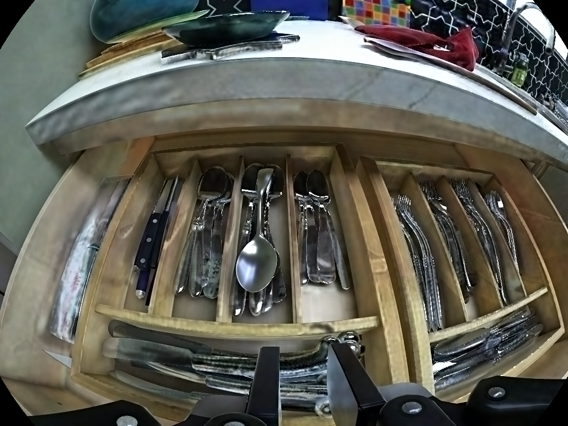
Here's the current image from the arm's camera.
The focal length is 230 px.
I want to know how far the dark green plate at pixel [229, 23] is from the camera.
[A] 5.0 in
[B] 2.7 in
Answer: [A]
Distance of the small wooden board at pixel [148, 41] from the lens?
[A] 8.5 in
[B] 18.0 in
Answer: [A]
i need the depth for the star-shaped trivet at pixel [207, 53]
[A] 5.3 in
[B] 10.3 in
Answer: [A]
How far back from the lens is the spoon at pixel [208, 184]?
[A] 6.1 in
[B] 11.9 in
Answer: [B]
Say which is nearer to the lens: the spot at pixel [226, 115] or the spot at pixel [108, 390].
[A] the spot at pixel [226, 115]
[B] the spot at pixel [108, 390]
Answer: [B]
